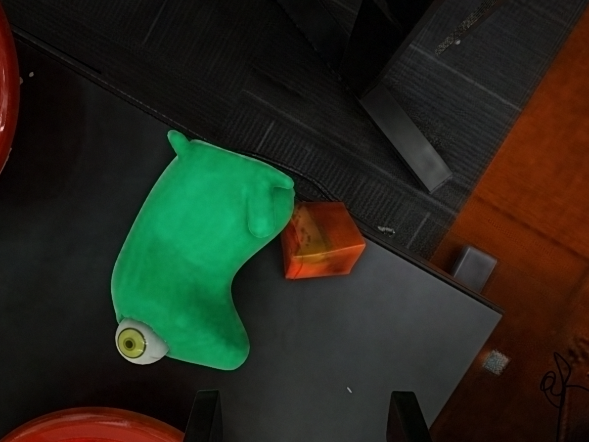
i need the depth for the orange-red block at (318, 253)
207 millimetres or so.
Give the depth of the green toy at (199, 324) relative to the camera.
Somewhere near 196 millimetres.
What's the distance from my viewpoint to the point at (186, 1)?
Around 942 millimetres.
how far is it the point at (99, 258) to the orange-red block at (318, 253)
Somewhere around 144 millimetres.
is the point at (391, 204) behind the point at (99, 258) depth-wise
yes
Estimate the real-world distance between the point at (547, 54) and the green toy at (199, 324).
It comes to 1070 millimetres.
